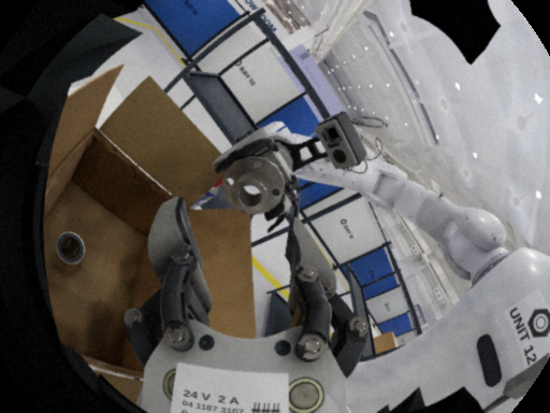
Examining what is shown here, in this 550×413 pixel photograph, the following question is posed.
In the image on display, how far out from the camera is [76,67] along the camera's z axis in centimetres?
0.9

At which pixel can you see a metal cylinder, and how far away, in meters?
(69, 266), 0.211 meters

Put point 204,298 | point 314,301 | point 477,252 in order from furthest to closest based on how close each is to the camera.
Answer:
point 477,252 > point 204,298 > point 314,301

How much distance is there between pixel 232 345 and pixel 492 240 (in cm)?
43.6

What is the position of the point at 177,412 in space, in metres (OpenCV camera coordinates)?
(-0.030, 0.063, 0.040)

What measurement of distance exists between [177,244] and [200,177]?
309 millimetres

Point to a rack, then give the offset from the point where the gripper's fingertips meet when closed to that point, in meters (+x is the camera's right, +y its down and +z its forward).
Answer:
[229,108], offset (-0.192, -0.462, 0.778)

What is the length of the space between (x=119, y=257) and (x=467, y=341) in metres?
0.60

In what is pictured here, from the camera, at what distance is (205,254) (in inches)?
12.97

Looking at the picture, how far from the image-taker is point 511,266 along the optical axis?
0.16m

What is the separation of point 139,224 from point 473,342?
2.015 ft

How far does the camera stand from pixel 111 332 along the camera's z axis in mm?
259

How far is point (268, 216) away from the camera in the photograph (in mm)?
195

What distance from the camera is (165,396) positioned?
1.71 inches

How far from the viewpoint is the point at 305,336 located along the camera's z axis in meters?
0.06

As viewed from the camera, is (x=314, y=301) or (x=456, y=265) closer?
(x=314, y=301)

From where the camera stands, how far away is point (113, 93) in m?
0.47

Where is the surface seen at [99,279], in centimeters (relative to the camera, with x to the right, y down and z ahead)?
(-32.5, 13.4, 29.1)

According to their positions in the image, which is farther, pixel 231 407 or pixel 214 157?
pixel 214 157
